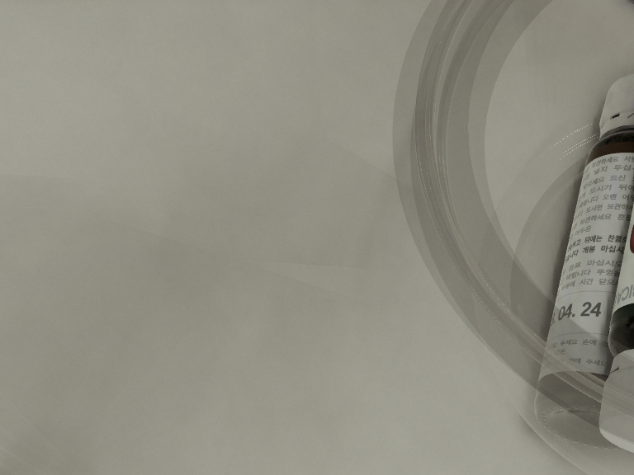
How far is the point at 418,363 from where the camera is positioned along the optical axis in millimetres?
310

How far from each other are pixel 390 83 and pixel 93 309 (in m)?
0.086

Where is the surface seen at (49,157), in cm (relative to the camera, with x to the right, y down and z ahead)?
(-6.2, -1.9, 34.2)

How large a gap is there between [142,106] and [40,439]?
0.084 meters

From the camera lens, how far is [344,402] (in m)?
0.307

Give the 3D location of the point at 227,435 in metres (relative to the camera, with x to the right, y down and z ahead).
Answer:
(-0.019, 0.041, 0.306)

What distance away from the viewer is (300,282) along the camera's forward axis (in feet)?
1.054

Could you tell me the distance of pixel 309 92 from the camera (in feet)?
1.127

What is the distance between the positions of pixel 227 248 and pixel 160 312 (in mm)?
21

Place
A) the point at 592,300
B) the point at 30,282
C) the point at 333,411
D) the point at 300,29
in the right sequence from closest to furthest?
1. the point at 592,300
2. the point at 333,411
3. the point at 30,282
4. the point at 300,29

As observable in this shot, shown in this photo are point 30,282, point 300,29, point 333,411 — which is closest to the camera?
point 333,411

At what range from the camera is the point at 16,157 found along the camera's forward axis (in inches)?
13.48

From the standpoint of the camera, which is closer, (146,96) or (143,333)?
(143,333)

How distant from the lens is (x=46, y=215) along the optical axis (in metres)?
0.335

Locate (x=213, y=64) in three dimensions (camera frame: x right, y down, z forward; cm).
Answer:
(-2.5, -4.1, 35.0)

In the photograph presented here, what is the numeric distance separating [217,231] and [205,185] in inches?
0.48

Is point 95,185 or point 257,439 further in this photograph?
point 95,185

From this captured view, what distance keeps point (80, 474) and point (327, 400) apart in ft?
0.176

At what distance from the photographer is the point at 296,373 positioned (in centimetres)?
31.1

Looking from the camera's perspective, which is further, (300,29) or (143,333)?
(300,29)

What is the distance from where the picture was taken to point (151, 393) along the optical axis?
312mm

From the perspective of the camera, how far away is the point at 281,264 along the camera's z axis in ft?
1.062

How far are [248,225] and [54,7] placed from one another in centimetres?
8.0
